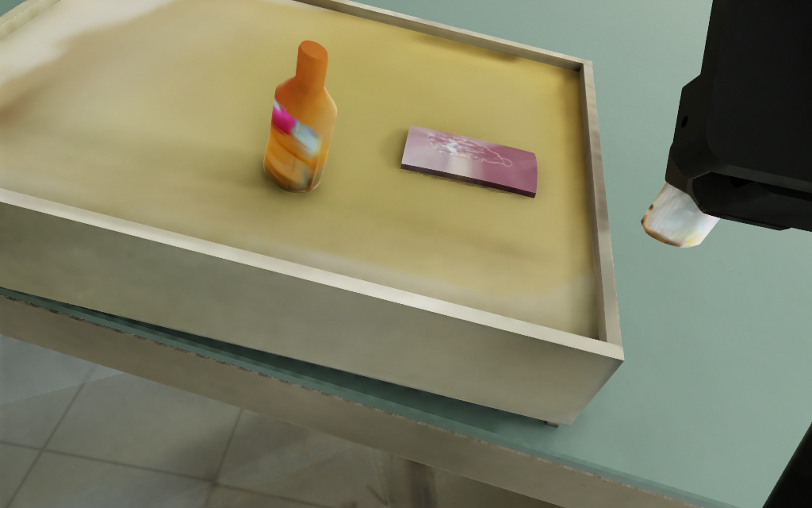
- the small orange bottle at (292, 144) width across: 1.0 inches
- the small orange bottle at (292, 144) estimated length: 2.5 inches
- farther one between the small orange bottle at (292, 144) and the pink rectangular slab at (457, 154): the pink rectangular slab
